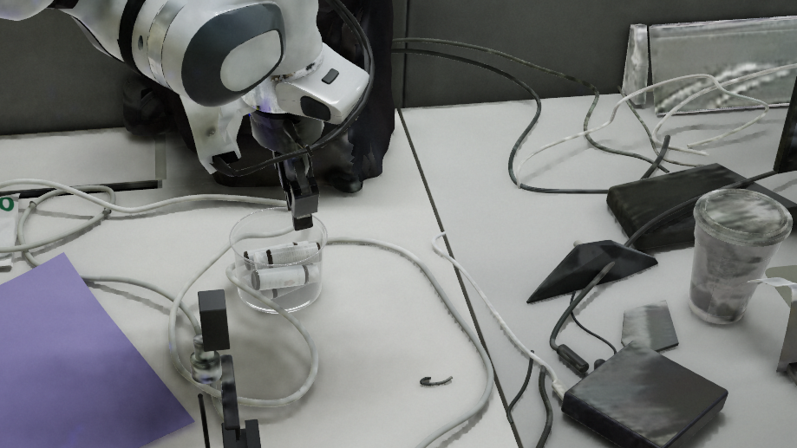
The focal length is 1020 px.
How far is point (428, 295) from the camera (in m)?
1.23
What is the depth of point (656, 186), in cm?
135.1
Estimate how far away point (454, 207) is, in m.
1.36
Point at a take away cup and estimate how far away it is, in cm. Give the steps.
Location: (728, 263)
Endpoints: (690, 280), (789, 280)
Apparent size = 789 - 690 = 99 px
Actual size: about 11.0 cm
Distance = focal length * actual size / apparent size = 1020 * 11.0 / 99 = 113.3 cm
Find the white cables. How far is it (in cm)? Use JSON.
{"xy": [136, 209], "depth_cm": 133.2}
